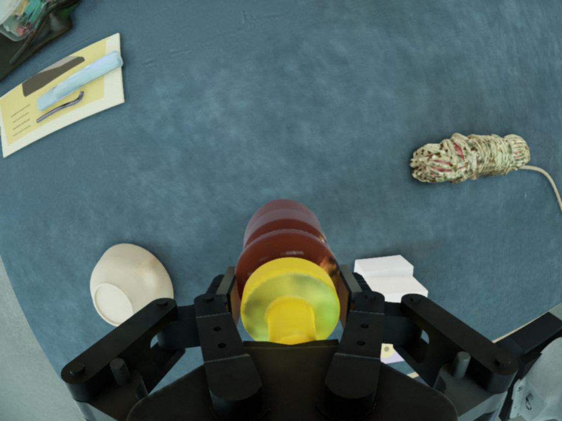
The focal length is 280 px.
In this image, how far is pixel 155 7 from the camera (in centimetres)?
25.6

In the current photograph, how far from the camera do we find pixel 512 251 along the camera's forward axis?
1.024 ft

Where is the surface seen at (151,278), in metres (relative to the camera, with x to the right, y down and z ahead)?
(-0.145, 0.076, 0.288)

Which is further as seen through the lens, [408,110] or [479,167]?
[408,110]

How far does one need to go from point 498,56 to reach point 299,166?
1.054 feet

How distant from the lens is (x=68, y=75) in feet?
0.868

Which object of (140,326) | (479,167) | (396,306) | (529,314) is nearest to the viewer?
(140,326)

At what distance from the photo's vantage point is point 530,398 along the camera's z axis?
0.308m

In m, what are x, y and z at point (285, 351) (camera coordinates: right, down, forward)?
(0.001, 0.043, 0.078)

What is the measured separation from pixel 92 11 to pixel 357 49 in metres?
0.350

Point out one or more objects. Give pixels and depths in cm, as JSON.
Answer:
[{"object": "light blue bar", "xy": [60, 91], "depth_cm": 25.9}]

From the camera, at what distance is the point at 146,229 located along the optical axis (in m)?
0.306

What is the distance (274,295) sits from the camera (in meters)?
0.111

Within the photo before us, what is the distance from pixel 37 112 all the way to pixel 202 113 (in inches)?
10.07

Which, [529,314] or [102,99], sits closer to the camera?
[102,99]

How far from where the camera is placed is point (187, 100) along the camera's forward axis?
0.279m

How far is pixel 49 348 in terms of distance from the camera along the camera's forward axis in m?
0.348

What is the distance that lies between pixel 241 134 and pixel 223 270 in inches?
6.04
